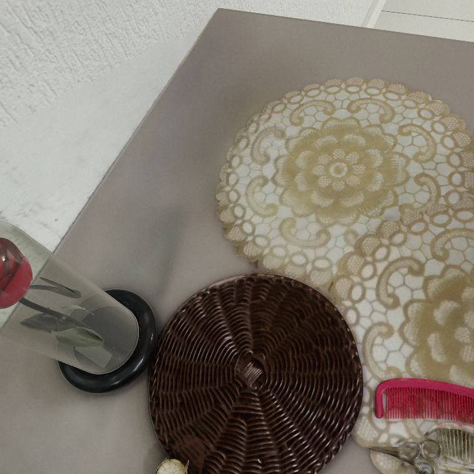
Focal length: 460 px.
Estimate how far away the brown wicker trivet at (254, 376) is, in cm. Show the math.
Real size ≈ 25.1 cm
Opposite edges: (149, 376), (363, 376)
Apparent size = 363 − 149 = 214 px
Depth = focal length × real size / apparent size = 460 × 25.1 / 214 = 54.0 cm
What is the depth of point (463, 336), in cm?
50.7
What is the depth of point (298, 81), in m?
0.735
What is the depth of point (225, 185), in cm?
66.7
